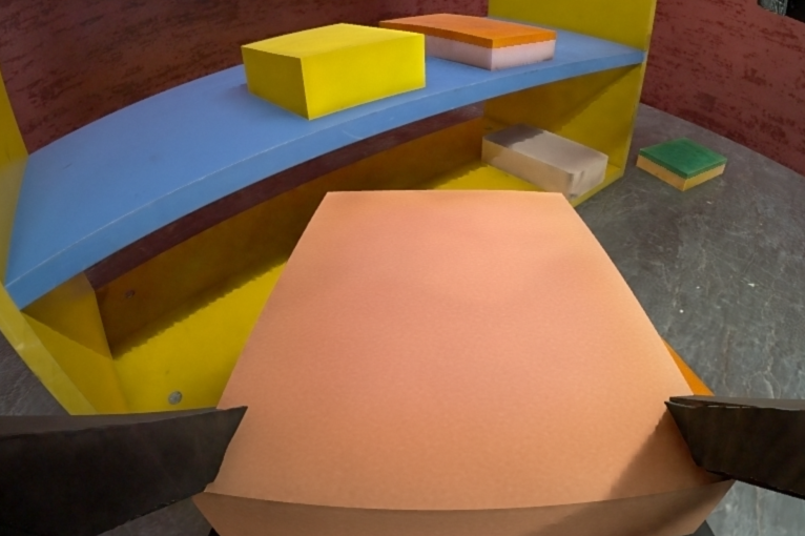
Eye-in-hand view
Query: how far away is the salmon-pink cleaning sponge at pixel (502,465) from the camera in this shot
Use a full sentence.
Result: From the viewpoint of this photo, the salmon-pink cleaning sponge at pixel (502,465) is 2.0 inches away.
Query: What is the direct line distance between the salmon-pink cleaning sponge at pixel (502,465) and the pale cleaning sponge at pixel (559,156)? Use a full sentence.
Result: The direct distance between the salmon-pink cleaning sponge at pixel (502,465) and the pale cleaning sponge at pixel (559,156) works out to 15.4 inches.
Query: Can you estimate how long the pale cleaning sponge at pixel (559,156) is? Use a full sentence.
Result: Physically, the pale cleaning sponge at pixel (559,156) is about 4.9 inches in length.
